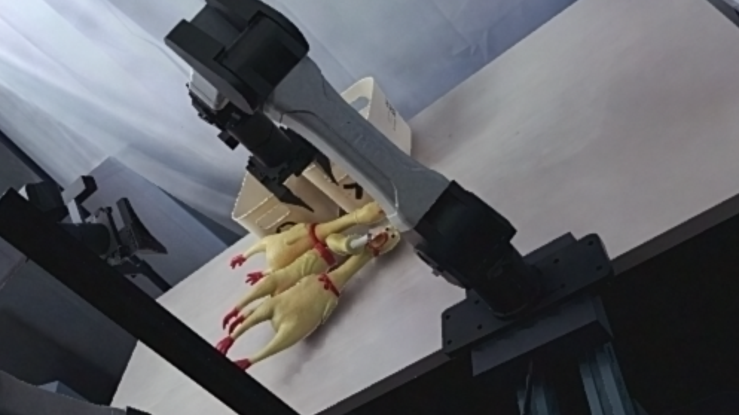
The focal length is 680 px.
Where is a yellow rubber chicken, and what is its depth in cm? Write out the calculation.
Pixel: (311, 290)
Edge pixels: (301, 279), (327, 318)
Size in the image = √((327 - 301)² + (318 - 279)²) = 47 px
Physical size ≈ 7.7 cm
Distance from the camera = focal length · physical size / size in the image = 680 · 7.7 / 47 = 111.4 cm
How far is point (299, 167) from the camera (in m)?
1.022
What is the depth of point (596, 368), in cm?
67.3
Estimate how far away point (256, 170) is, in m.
1.076
